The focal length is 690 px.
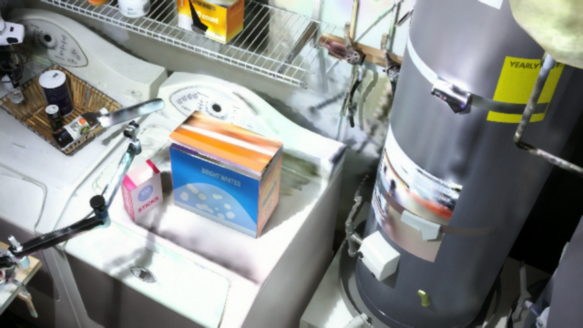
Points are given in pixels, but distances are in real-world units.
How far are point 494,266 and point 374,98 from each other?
27.94 inches

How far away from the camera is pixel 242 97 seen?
2227 mm

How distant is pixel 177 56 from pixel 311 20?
688mm

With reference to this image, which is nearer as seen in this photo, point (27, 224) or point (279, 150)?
point (279, 150)

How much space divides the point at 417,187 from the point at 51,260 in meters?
1.191

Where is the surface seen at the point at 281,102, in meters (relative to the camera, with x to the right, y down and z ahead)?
(-0.040, -0.235, 2.657)

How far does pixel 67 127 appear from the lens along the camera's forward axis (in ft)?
7.265

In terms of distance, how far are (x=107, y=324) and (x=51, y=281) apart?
239 mm

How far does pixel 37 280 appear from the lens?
95.16 inches

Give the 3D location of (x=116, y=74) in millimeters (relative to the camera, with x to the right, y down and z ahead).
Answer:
(-606, -310, 2399)

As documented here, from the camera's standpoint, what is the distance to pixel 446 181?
5.934 feet

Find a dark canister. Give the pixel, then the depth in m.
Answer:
[63,97], 2.282 m

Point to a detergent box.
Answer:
[247,172]

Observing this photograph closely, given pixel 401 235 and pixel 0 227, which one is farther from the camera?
pixel 0 227

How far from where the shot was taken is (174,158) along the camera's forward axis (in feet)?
6.374

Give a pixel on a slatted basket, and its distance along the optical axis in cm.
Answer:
(37,117), 233.1 cm

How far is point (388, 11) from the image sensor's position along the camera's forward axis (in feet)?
7.120

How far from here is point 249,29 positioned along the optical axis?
8.066 feet

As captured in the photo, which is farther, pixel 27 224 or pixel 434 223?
pixel 27 224

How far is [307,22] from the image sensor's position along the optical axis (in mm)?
2330
